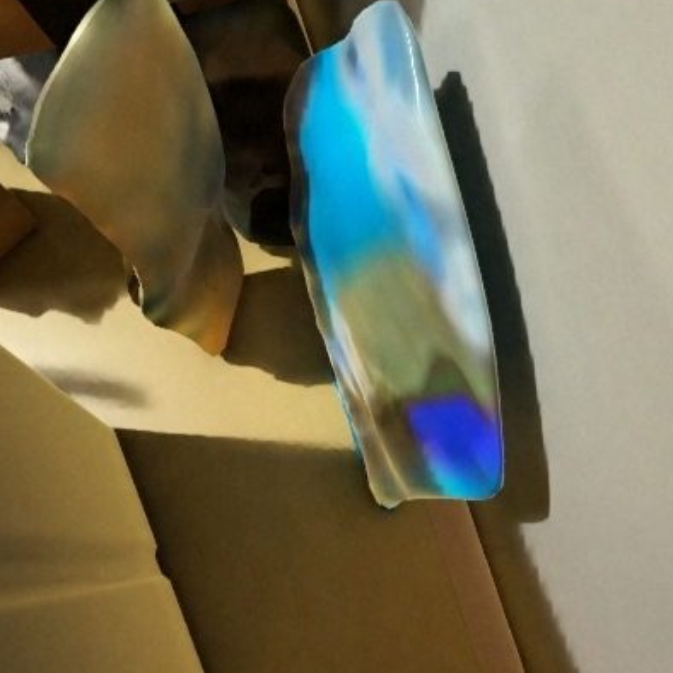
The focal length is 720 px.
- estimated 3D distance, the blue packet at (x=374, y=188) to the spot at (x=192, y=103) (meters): 0.092
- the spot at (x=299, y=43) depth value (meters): 0.408
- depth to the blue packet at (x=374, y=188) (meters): 0.259
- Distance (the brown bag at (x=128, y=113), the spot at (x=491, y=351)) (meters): 0.149
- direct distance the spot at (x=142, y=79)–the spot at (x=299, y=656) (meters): 0.311
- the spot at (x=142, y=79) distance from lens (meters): 0.262
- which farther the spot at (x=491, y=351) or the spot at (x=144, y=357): spot at (x=144, y=357)
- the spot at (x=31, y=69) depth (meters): 0.460
